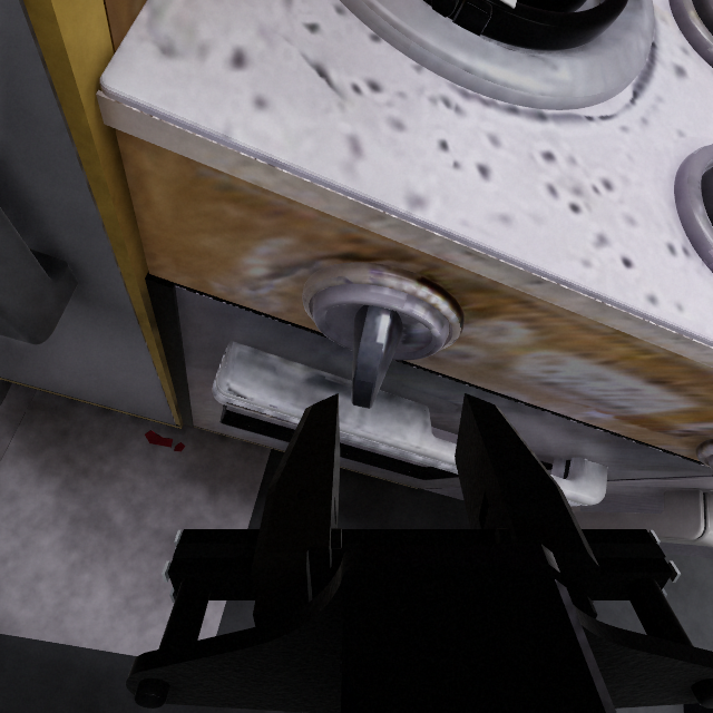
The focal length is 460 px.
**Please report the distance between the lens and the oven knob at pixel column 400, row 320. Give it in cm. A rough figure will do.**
14 cm

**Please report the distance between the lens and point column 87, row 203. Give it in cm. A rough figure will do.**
12 cm

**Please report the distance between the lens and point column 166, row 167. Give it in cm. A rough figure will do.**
11 cm

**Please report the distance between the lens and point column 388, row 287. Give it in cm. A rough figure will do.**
13 cm

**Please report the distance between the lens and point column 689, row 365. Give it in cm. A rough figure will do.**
15 cm

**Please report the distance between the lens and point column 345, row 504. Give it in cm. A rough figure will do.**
58 cm

